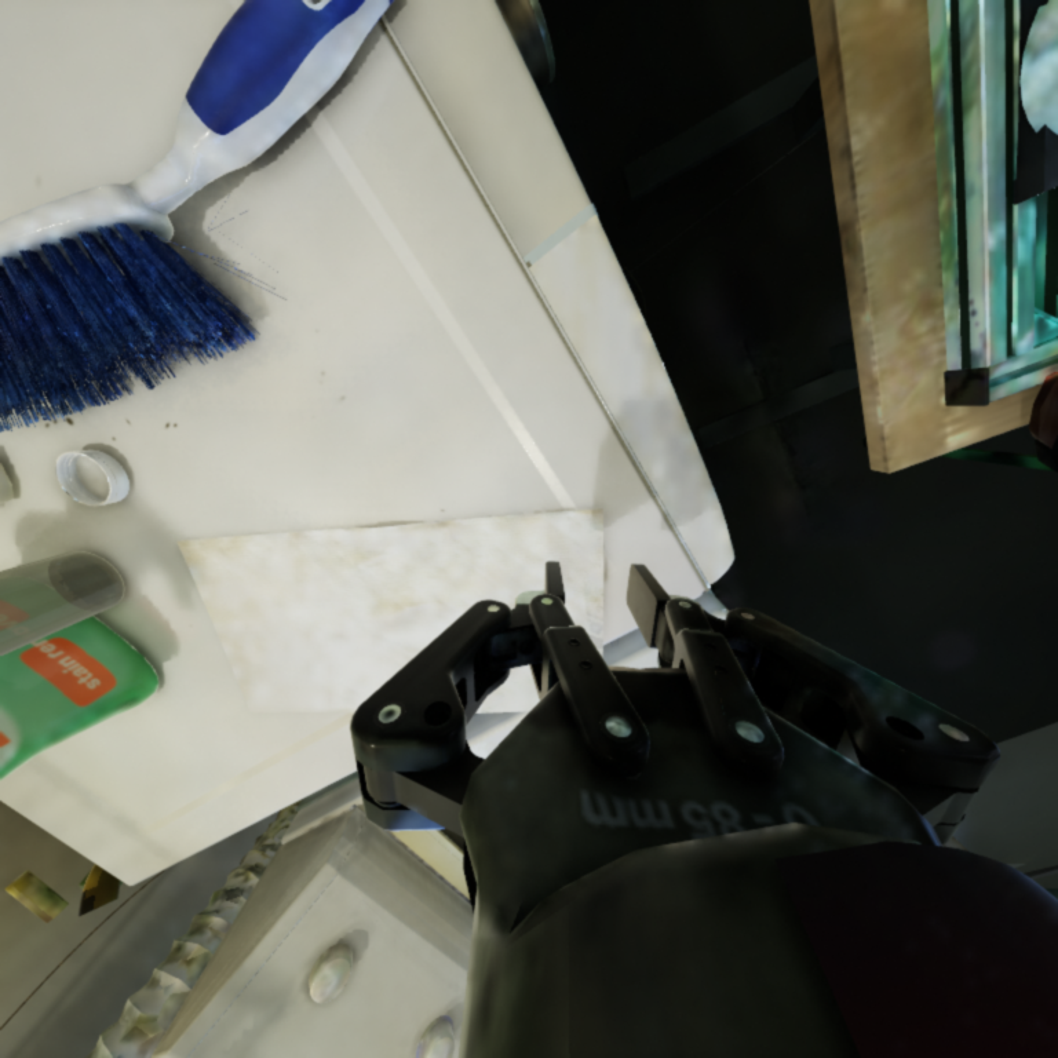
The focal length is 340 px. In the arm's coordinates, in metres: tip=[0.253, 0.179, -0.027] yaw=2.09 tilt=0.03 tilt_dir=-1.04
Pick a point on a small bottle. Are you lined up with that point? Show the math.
Small bottle: pixel (97, 588)
Going straight down, the gripper lands at: (580, 544)
Error right in the image ≈ -0.314 m
Error up in the image ≈ -0.042 m
Image right, in the arm's axes = (cos(yaw), sin(yaw)) = (cos(2.09), sin(2.09)) = (-0.496, 0.868)
Image up, in the arm's axes = (-sin(yaw), cos(yaw)) = (-0.868, -0.496)
Move = error right × image right + error up × image up = -0.314 × (-0.496, 0.868) + (-0.042) × (-0.868, -0.496) = (0.192, -0.252) m
Goal = tip + move = (0.253, 0.179) + (0.192, -0.252) = (0.445, -0.073) m
Distance to move = √(0.192² + (-0.252)²) = 0.317 m
Lined up (within 0.02 m)? 0.317 ≥ 0.02, so no
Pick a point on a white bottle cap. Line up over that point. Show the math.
White bottle cap: pixel (76, 480)
Going straight down, the gripper lands at: (580, 544)
Error right in the image ≈ -0.318 m
Error up in the image ≈ 0.028 m
Image right, in the arm's axes = (cos(yaw), sin(yaw)) = (cos(2.09), sin(2.09)) = (-0.496, 0.868)
Image up, in the arm's axes = (-sin(yaw), cos(yaw)) = (-0.868, -0.496)
Move = error right × image right + error up × image up = -0.318 × (-0.496, 0.868) + 0.028 × (-0.868, -0.496) = (0.133, -0.290) m
Goal = tip + move = (0.253, 0.179) + (0.133, -0.290) = (0.386, -0.111) m
Distance to move = √(0.133² + (-0.290)²) = 0.319 m
Lined up already (within 0.02 m)? 0.319 ≥ 0.02, so no
